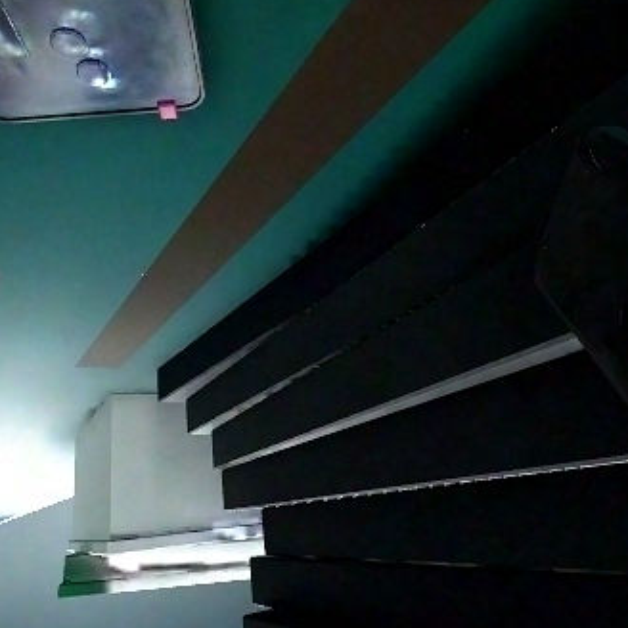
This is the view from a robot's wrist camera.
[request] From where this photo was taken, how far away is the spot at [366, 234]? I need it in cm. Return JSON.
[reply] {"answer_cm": 26.2}
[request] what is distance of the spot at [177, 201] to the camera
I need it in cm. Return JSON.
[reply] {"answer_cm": 23.7}
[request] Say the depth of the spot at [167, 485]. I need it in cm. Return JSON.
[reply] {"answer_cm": 55.0}
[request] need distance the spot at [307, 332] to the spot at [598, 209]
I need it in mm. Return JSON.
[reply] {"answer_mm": 225}
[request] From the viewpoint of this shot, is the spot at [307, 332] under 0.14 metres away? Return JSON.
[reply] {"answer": false}
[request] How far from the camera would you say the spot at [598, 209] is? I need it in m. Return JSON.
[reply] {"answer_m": 0.071}
